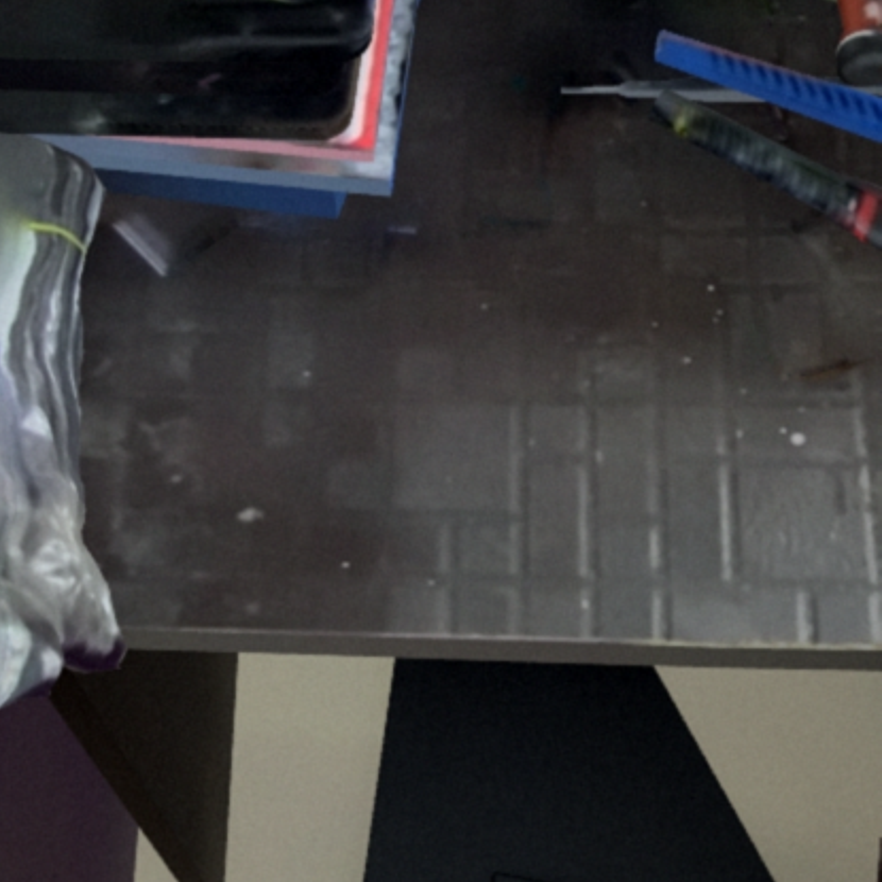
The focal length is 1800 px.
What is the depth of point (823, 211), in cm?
52.8
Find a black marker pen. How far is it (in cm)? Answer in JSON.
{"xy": [710, 126], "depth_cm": 53.8}
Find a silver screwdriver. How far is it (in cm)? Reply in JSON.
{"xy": [708, 88], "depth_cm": 54.9}
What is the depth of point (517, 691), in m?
1.213
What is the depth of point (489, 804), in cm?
118.4
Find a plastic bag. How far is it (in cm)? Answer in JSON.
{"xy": [3, 258], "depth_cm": 51.5}
